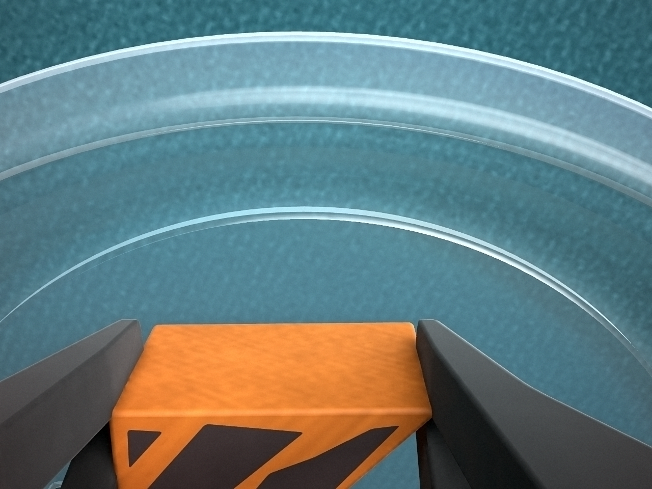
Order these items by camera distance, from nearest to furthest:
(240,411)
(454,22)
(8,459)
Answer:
1. (8,459)
2. (240,411)
3. (454,22)

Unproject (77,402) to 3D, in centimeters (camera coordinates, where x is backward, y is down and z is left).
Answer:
(-8.6, 1.8, 2.8)

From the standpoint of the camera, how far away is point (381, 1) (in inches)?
5.06

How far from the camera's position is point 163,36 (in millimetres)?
130

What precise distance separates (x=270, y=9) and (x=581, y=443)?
90 millimetres

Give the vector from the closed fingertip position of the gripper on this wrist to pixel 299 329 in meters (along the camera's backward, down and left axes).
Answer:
(-0.005, -0.003, -0.003)

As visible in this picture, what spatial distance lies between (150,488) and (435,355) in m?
0.041

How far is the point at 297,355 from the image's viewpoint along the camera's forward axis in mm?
113

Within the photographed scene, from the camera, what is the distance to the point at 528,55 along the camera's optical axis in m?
0.131

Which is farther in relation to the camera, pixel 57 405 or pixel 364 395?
pixel 364 395

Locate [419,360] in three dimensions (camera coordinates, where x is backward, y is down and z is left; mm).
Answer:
(-110, 16, -13)

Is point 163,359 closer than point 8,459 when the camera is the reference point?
No

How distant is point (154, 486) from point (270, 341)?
2.7cm

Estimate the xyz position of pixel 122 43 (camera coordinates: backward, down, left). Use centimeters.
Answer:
(-13.0, -3.4, 3.4)

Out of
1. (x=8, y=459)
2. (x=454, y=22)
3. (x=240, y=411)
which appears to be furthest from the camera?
(x=454, y=22)

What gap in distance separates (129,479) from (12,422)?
34mm

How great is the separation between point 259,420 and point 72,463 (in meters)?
0.026

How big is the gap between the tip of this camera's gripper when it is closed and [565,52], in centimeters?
7.0

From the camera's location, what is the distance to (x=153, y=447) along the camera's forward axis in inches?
3.92

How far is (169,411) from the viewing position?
0.098 metres

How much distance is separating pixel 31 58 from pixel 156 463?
7.2 cm

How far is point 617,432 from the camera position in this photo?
2.64 inches

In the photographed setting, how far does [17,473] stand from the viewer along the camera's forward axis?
72 millimetres

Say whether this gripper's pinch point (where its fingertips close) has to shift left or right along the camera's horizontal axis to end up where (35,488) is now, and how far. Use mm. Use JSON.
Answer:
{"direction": "left", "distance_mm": 21}

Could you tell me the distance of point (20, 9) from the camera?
5.06 inches
